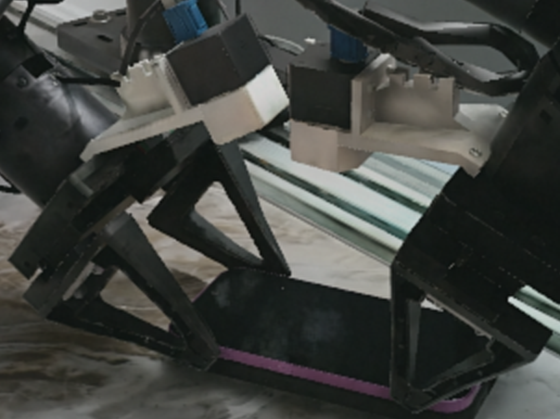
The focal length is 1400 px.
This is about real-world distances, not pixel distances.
Measured point to point, point column 353, row 201 and point column 262, row 225 are 12.7 centimeters apart.
The distance from point column 416, row 308 to point column 221, row 162 is 16.0 centimeters.
The actual distance between point column 514, row 321 and point column 273, row 405 is close to 13.6 centimeters.
Point column 353, row 201 lies at roughly 80.5 centimeters from the camera.
Of point column 262, row 225 and point column 416, row 308, the one farther from the camera is point column 262, row 225.
Measured from the camera, the closer of point column 514, row 321 and point column 221, row 162 is point column 514, row 321.
The distance from the camera to point column 496, row 28 is 57.6 centimeters.
Along the camera's viewing axis, point column 273, row 405 is 62.6 centimeters out.
